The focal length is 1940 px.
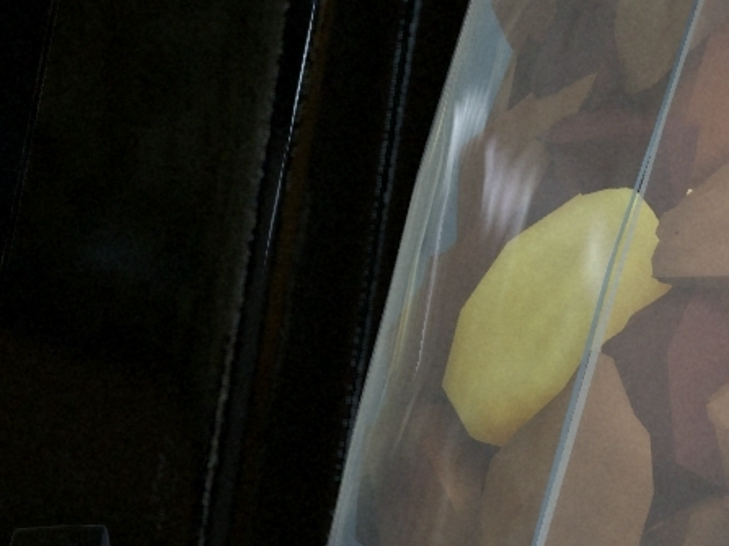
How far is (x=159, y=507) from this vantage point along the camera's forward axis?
0.180 meters

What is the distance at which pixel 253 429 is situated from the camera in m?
0.180

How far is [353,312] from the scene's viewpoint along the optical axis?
18.9 cm

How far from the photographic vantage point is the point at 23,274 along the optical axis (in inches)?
7.70

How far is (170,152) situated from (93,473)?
3.2cm

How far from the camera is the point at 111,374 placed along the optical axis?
187mm

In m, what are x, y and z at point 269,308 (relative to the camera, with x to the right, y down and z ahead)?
(-0.009, 0.003, 0.182)

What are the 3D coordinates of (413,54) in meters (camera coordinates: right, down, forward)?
(0.005, -0.024, 0.209)

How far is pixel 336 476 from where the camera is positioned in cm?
18.7

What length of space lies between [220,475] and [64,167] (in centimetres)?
3.8

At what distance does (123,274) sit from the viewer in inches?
7.45

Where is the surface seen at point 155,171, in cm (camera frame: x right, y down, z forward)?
(-2.1, -1.0, 19.1)

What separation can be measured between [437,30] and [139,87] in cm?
3.7

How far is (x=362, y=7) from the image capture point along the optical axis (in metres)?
0.190

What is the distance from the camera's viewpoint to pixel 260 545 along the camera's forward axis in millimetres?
178
